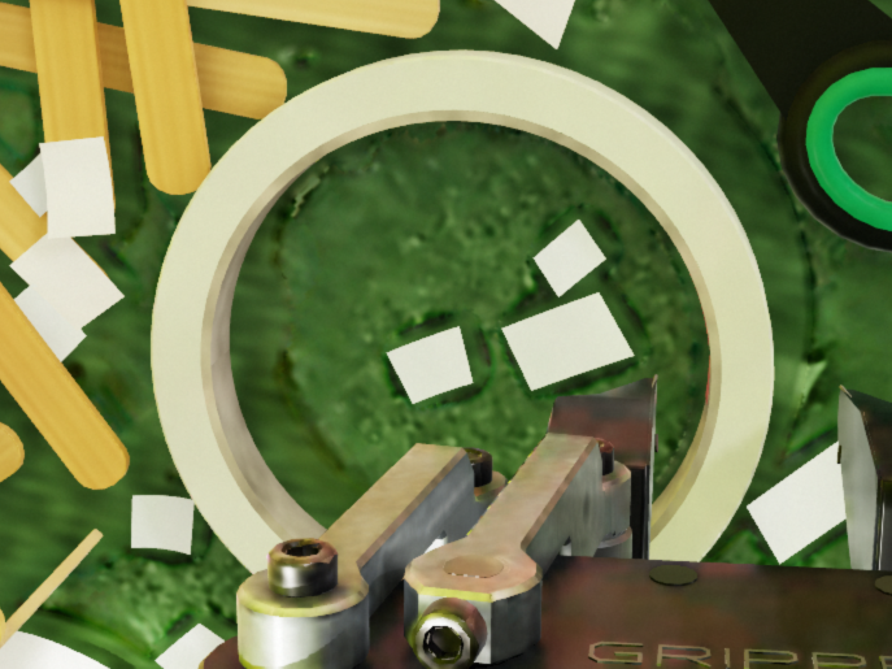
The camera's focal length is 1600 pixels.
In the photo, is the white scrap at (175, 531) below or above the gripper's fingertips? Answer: below
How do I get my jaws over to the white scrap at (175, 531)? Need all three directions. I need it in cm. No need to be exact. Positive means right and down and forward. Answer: [-9, 3, 2]
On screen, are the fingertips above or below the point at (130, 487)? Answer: above
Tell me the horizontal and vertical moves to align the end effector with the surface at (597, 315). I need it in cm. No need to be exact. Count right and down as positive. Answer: [-2, -1]
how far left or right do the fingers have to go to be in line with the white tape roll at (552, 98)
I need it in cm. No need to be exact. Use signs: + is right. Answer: -3
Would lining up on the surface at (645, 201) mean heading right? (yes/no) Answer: no
